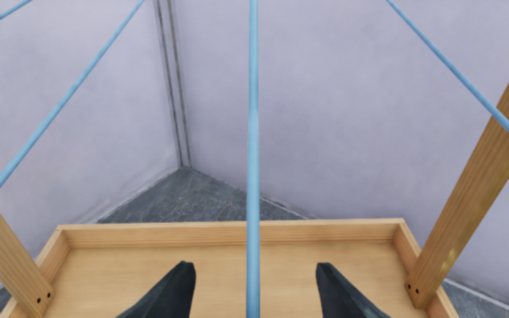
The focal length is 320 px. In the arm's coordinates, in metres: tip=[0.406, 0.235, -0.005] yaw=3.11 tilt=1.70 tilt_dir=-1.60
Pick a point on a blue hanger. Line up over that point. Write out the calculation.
Blue hanger: pixel (29, 143)
Spot straight below the gripper: (253, 271)
Error right in the picture: about -0.119 m
Error up in the picture: about 0.070 m
Picture right, in the arm's axes = (cos(yaw), sin(yaw)) = (cos(3.11), sin(3.11)) = (-1.000, 0.032)
Picture up, in the arm's axes = (-sin(yaw), cos(yaw)) = (-0.032, -1.000)
Move = error right * picture right + error up * picture up = -0.119 * (-1.000, 0.032) + 0.070 * (-0.032, -1.000) = (0.117, -0.074) m
Goal = tip + move = (0.406, 0.235) + (0.117, -0.074) = (0.523, 0.161) m
Length of the move = sqrt(0.117^2 + (-0.074)^2) = 0.138 m
Lined up to begin with (within 0.02 m)? 0.138 >= 0.02, so no
